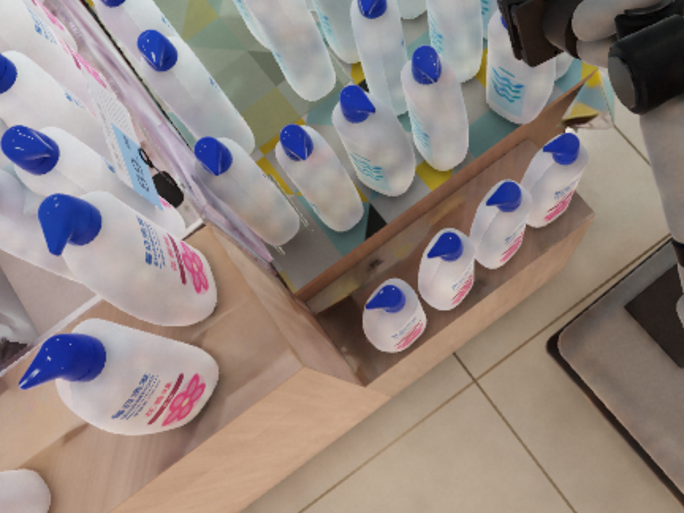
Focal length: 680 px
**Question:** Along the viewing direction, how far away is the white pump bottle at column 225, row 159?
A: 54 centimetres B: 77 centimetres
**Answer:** B

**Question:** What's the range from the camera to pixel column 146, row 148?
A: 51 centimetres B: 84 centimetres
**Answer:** B

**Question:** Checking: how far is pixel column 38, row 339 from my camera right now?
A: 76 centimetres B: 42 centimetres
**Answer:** A

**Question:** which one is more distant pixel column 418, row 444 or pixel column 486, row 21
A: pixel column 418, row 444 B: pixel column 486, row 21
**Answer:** A

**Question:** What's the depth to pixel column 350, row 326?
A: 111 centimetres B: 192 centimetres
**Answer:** A

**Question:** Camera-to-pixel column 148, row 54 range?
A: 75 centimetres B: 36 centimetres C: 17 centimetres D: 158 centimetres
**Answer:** A

